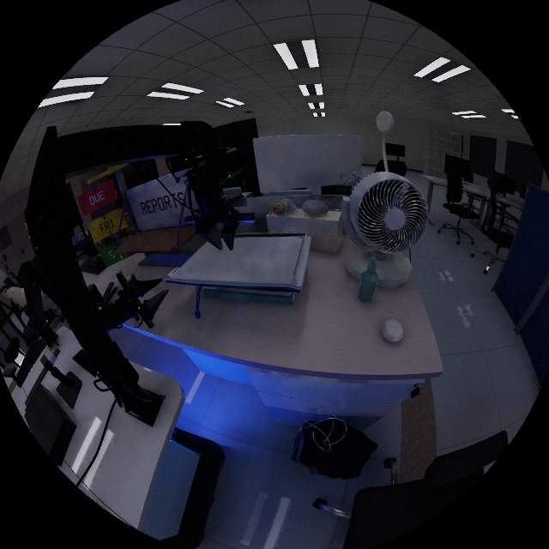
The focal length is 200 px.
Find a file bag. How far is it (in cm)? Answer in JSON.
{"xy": [218, 271], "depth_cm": 44.0}
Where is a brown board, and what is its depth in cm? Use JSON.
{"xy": [148, 238], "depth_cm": 64.1}
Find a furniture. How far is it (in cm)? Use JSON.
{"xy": [374, 409], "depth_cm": 45.6}
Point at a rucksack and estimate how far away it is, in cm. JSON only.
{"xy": [331, 441], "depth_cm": 44.6}
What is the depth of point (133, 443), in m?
0.21
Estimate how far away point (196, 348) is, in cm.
40.3
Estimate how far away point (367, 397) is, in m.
0.40
